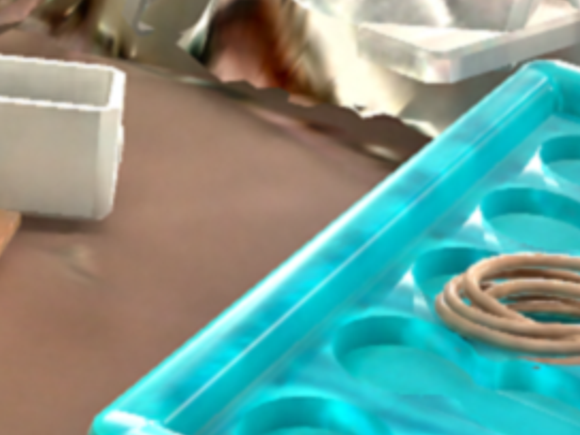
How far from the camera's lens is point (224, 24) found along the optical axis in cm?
22.4

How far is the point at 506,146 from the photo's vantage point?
0.603 ft

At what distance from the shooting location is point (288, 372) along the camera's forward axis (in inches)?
5.61

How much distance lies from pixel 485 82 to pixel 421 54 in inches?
0.67

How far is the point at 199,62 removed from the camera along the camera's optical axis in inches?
9.31

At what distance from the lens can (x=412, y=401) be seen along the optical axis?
14.1 cm

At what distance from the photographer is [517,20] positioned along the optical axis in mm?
201

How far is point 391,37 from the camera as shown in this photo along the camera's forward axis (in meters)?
0.200

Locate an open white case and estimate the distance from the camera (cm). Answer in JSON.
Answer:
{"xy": [52, 109], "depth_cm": 17.8}

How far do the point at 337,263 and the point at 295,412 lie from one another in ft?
0.059

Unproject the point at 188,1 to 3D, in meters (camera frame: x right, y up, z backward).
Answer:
(-0.014, 0.029, -0.237)

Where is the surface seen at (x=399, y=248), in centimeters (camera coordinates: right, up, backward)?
(1.0, -0.3, -16.3)

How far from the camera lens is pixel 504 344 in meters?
0.149

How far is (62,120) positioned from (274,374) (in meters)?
0.048
